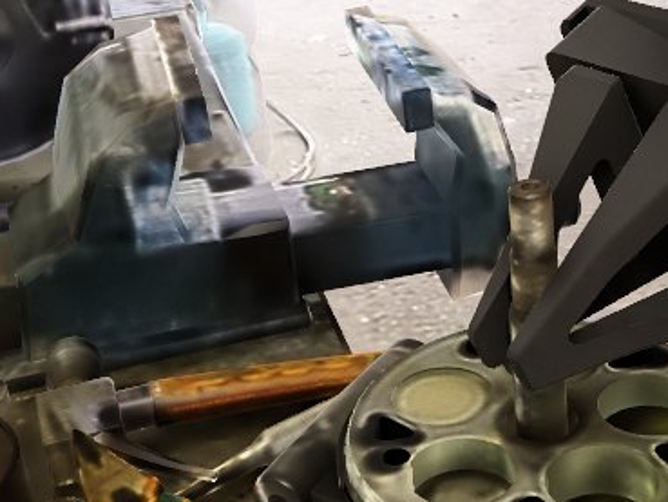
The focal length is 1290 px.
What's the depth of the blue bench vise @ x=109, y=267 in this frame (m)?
0.654 m

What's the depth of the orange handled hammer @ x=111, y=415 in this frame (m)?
0.581 m

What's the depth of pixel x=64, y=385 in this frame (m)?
0.615 m

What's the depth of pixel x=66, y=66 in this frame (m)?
0.815 m

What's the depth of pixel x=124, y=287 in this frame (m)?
0.660 m

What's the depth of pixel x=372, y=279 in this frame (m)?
0.702 m

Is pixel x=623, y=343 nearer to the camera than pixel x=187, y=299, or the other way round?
pixel x=623, y=343

